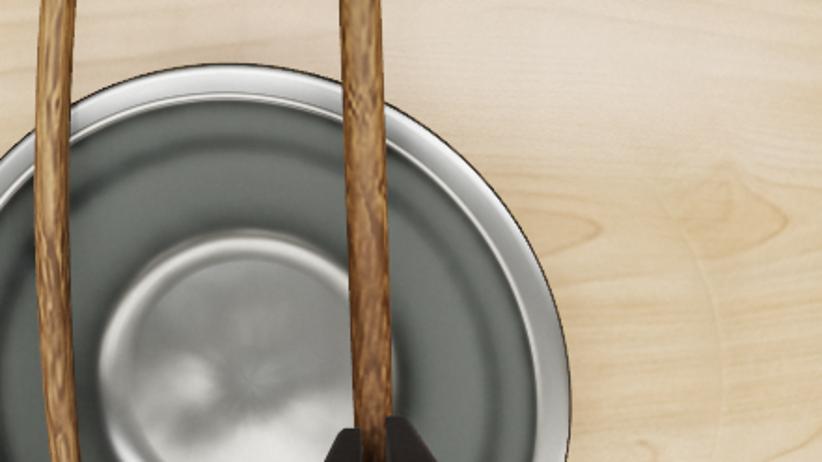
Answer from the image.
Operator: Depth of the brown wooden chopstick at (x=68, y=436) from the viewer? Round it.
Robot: 13 cm.
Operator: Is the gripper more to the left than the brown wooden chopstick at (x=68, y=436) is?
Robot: Nope.
